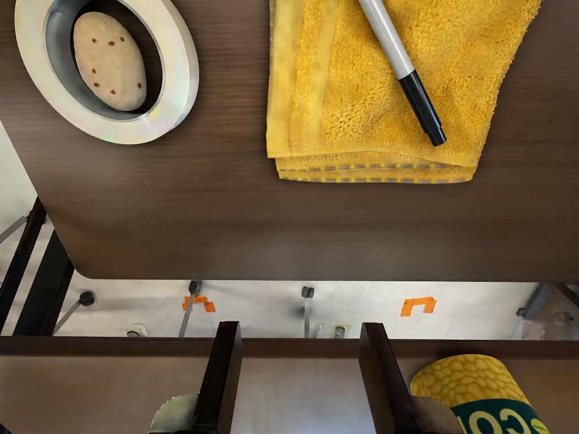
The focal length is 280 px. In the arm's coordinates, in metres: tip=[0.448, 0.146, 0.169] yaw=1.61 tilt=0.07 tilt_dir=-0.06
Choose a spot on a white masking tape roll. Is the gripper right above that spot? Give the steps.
White masking tape roll: pixel (169, 33)
Where the gripper would land: (295, 178)
Gap right in the image ≈ -0.084 m
Gap up in the image ≈ 0.111 m
Image right, in the arm's axes = (cos(yaw), sin(yaw)) = (cos(1.61), sin(1.61)) = (-0.039, 0.999)
Image up, in the arm's axes = (-sin(yaw), cos(yaw)) = (-0.999, -0.039)
Move = gap right × image right + gap up × image up = -0.084 × (-0.039, 0.999) + 0.111 × (-0.999, -0.039) = (-0.108, -0.088) m
New position = tip + move = (0.448, 0.146) + (-0.108, -0.088) = (0.340, 0.058) m
Length of the move = √((-0.108)² + (-0.088)²) = 0.139 m
Lined up (within 0.02 m)? 0.139 ≥ 0.02, so no
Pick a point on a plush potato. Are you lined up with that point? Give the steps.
Plush potato: pixel (112, 47)
Where the gripper would land: (295, 178)
Gap right in the image ≈ -0.121 m
Gap up in the image ≈ 0.103 m
Image right, in the arm's axes = (cos(yaw), sin(yaw)) = (cos(1.61), sin(1.61)) = (-0.039, 0.999)
Image up, in the arm's axes = (-sin(yaw), cos(yaw)) = (-0.999, -0.039)
Move = gap right × image right + gap up × image up = -0.121 × (-0.039, 0.999) + 0.103 × (-0.999, -0.039) = (-0.098, -0.125) m
New position = tip + move = (0.448, 0.146) + (-0.098, -0.125) = (0.350, 0.021) m
Length of the move = √((-0.098)² + (-0.125)²) = 0.159 m
Lined up (within 0.02 m)? 0.159 ≥ 0.02, so no
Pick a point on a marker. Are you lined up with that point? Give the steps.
Marker: pixel (401, 64)
Where the gripper would land: (295, 178)
Gap right in the image ≈ 0.066 m
Gap up in the image ≈ 0.093 m
Image right, in the arm's axes = (cos(yaw), sin(yaw)) = (cos(1.61), sin(1.61)) = (-0.039, 0.999)
Image up, in the arm's axes = (-sin(yaw), cos(yaw)) = (-0.999, -0.039)
Move = gap right × image right + gap up × image up = 0.066 × (-0.039, 0.999) + 0.093 × (-0.999, -0.039) = (-0.095, 0.062) m
New position = tip + move = (0.448, 0.146) + (-0.095, 0.062) = (0.353, 0.208) m
Length of the move = √((-0.095)² + 0.062²) = 0.113 m
Lined up (within 0.02 m)? 0.113 ≥ 0.02, so no
